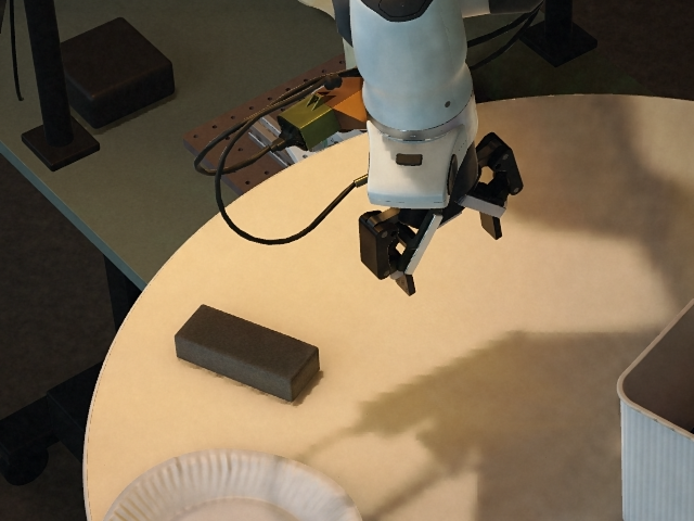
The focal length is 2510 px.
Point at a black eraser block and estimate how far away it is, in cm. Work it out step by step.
Location: (280, 352)
Endpoints: (181, 326), (312, 377)
Span in the image = sqrt((312 - 181)^2 + (377 - 326)^2) = 141 px
True span: about 12.9 cm
Distance = focal length * true span / span in the image = 2510 * 12.9 / 141 = 229.6 cm
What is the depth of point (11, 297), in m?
3.964
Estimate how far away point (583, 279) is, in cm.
233.9
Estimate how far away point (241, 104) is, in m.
2.875
